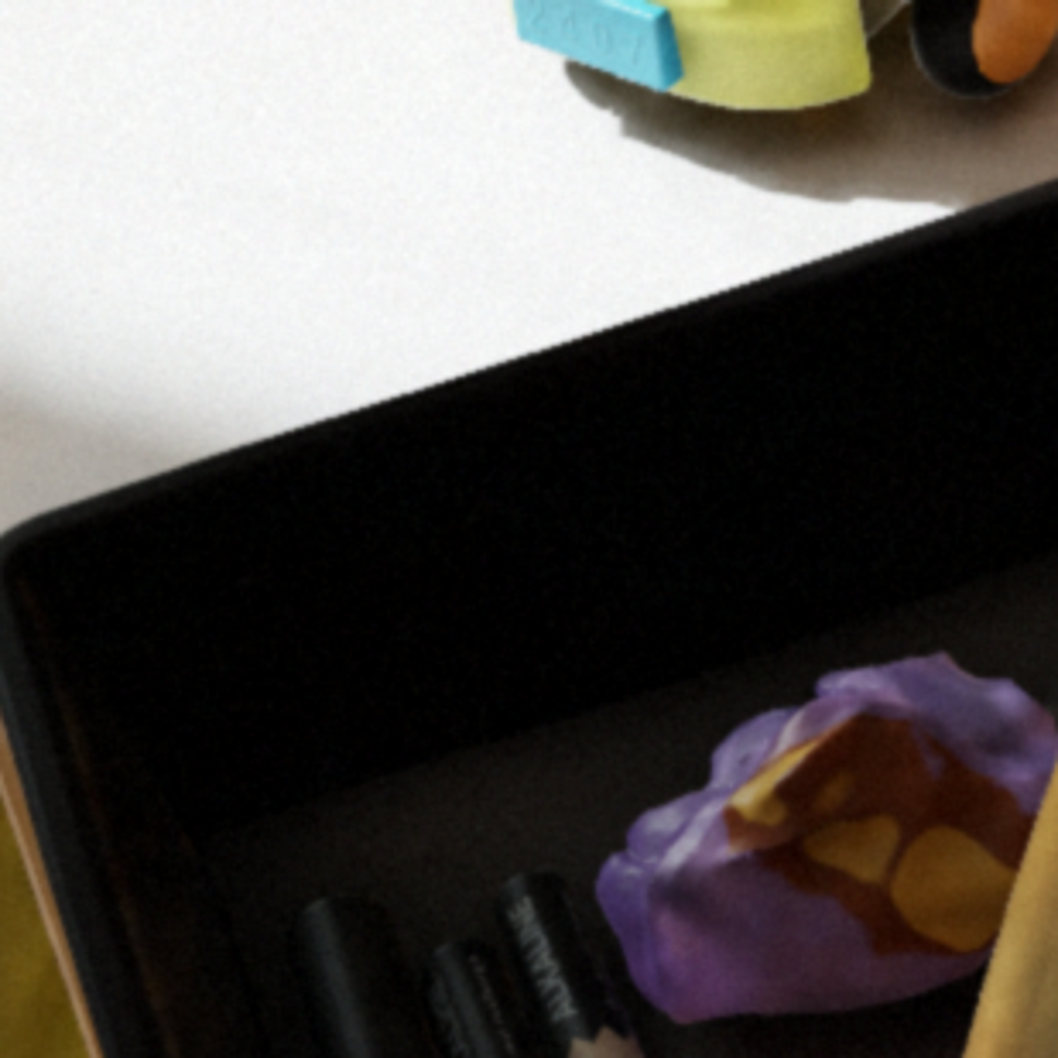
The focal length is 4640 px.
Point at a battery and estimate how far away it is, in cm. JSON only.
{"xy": [522, 909], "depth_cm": 57.1}
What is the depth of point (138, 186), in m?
0.72
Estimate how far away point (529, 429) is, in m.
0.59
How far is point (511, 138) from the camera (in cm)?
71.4
